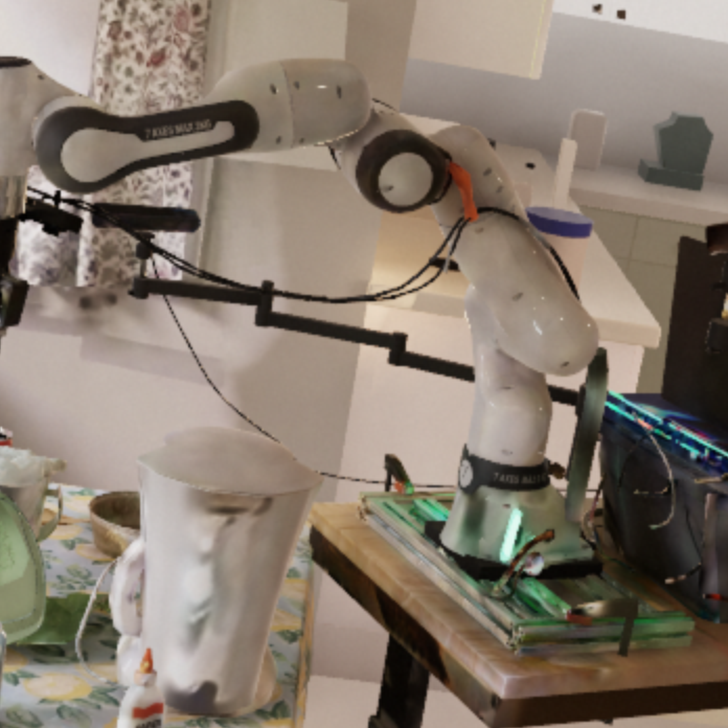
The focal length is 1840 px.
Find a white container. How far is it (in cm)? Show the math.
Pixel: (197, 580)
Endpoints: (173, 712), (240, 428)
Size in the image = √((240 − 173)² + (712 − 428)²) = 292 px
True size ≈ 35.3 cm
Depth = focal length × true size ÷ size in the image = 1840 × 35.3 ÷ 292 = 222.4 cm
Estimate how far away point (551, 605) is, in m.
2.476
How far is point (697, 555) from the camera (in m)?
2.605
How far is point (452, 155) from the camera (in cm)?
233.4
